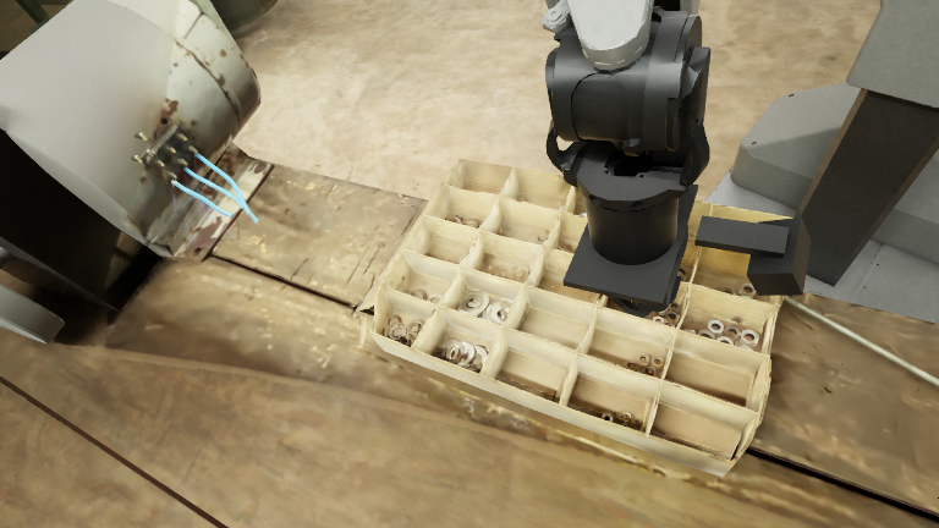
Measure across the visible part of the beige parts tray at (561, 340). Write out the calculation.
Real size ≈ 34.0 cm
Edges: (379, 277), (771, 349)
Apparent size = √((771 − 379)² + (349 − 277)²) = 399 px
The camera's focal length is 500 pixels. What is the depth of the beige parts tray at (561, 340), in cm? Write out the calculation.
Depth = focal length × real size / apparent size = 500 × 34.0 / 399 = 42.6 cm
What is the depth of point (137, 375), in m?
0.509
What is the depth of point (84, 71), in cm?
48.4
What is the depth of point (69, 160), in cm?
46.1
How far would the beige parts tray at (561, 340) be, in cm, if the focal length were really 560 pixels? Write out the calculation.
Depth = focal length × real size / apparent size = 560 × 34.0 / 399 = 47.7 cm
